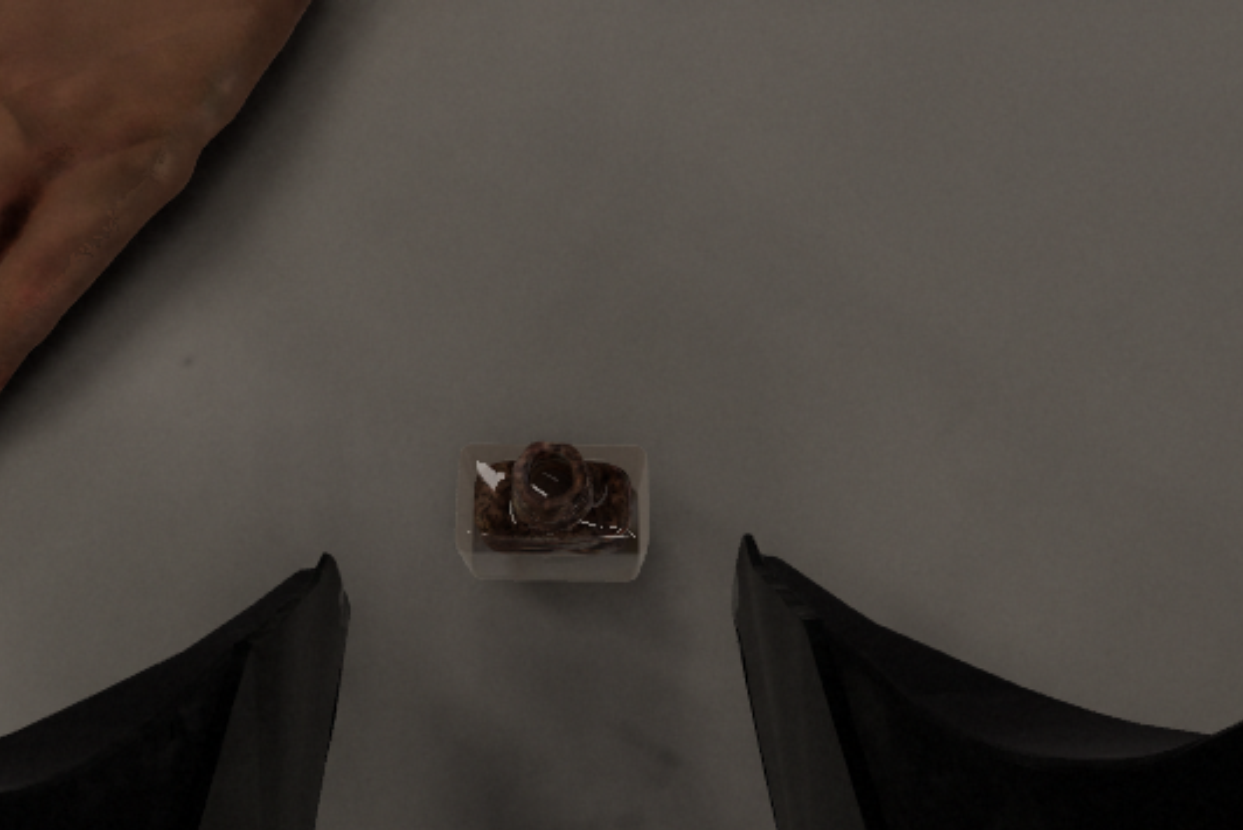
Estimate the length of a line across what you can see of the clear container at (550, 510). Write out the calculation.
Real size ≈ 3.4 cm
Edge pixels: (455, 509), (649, 513)
Apparent size = √((649 − 455)² + (513 − 509)²) = 194 px
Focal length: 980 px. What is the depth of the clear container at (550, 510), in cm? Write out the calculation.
Depth = focal length × real size / apparent size = 980 × 3.4 / 194 = 17.2 cm
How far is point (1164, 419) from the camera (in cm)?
21.2
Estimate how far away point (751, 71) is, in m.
0.240
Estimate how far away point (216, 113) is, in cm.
20.9
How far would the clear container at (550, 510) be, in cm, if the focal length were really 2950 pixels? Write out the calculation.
Depth = focal length × real size / apparent size = 2950 × 3.4 / 194 = 51.7 cm
